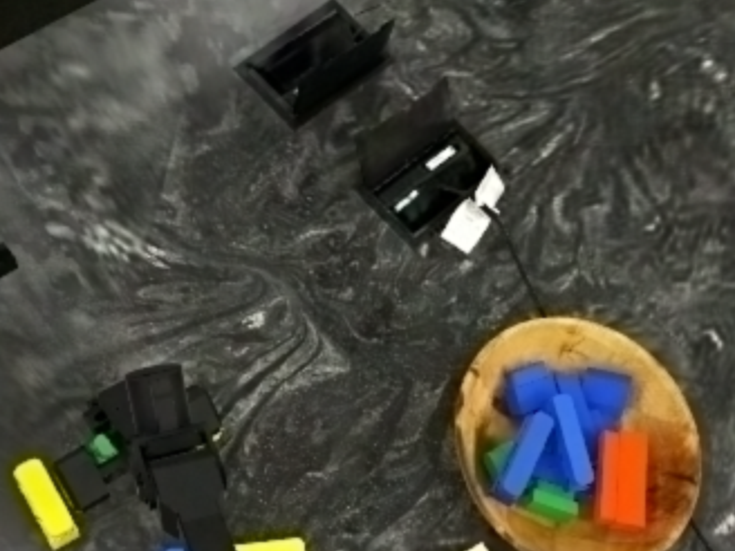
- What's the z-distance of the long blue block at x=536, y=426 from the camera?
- approx. 1.25 metres
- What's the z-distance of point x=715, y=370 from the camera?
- approx. 1.45 metres
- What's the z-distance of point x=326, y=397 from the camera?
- approx. 1.28 metres
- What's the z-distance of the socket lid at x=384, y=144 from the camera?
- approx. 1.43 metres
